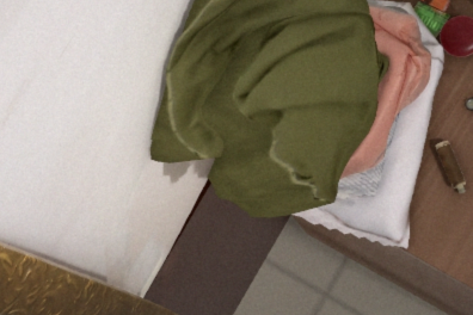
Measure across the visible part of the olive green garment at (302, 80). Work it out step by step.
Physical size ≈ 21.4 cm
Edges: (183, 29), (376, 112)
Size in pixels = sqrt((376 - 183)^2 + (112 - 29)^2) = 210 px
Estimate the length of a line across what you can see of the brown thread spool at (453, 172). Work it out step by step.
Physical size ≈ 6.0 cm
Edges: (441, 142), (462, 193)
Size in pixels = sqrt((462 - 441)^2 + (193 - 142)^2) = 55 px
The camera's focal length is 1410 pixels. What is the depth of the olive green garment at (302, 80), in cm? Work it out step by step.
Depth = focal length * physical size / size in pixels = 1410 * 21.4 / 210 = 143.7 cm
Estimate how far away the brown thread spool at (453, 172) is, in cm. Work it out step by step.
Depth = focal length * physical size / size in pixels = 1410 * 6.0 / 55 = 153.8 cm
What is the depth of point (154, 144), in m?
1.464
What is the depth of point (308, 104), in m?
1.376
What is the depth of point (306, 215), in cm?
155.2
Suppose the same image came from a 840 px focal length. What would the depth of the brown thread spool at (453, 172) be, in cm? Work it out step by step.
Depth = focal length * physical size / size in pixels = 840 * 6.0 / 55 = 91.6 cm
